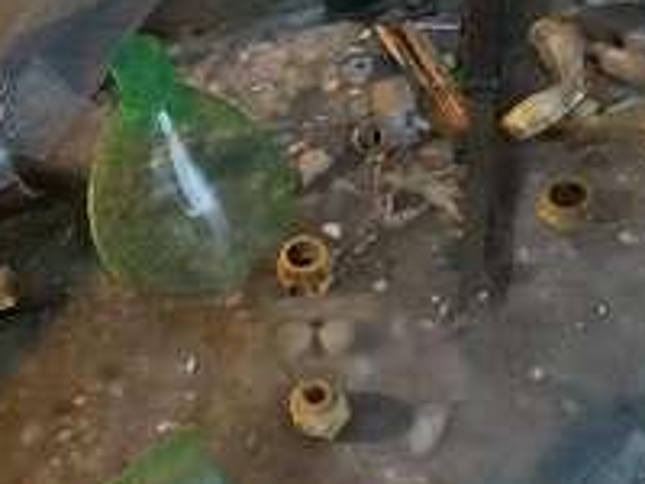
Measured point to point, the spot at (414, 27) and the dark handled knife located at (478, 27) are 0.04 m apart.
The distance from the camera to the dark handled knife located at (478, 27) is 0.64 m.
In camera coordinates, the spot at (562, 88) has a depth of 0.61 m.
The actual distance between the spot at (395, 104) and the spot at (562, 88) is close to 0.08 m.
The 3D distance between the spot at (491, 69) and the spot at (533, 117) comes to 0.04 m.
